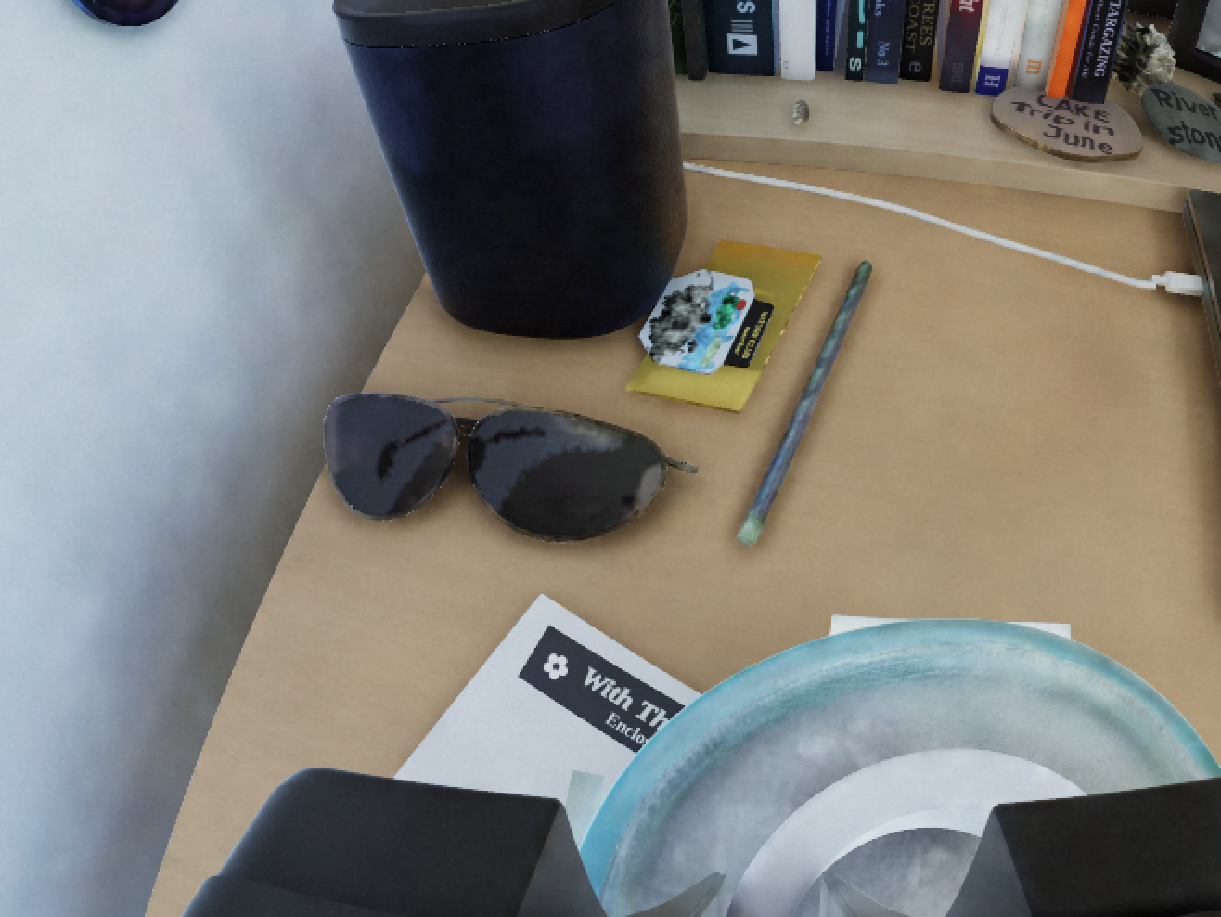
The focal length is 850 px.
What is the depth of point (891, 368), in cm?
35.5
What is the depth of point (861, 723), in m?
0.19
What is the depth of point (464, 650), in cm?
28.2
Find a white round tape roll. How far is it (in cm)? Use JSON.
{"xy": [956, 791], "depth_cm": 13.3}
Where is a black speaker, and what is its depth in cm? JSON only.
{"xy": [485, 121], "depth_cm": 28.2}
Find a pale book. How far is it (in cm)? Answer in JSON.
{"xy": [884, 10], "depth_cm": 43.0}
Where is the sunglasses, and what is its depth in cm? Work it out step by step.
Position in the image: (570, 468)
Endpoints: (502, 521), (516, 403)
Size in the image = √((516 − 502)² + (521 − 403)²) = 119 px
Actual size ≈ 4.5 cm
Distance from the camera = focal length × actual size / size in the image = 850 × 4.5 / 119 = 32.1 cm
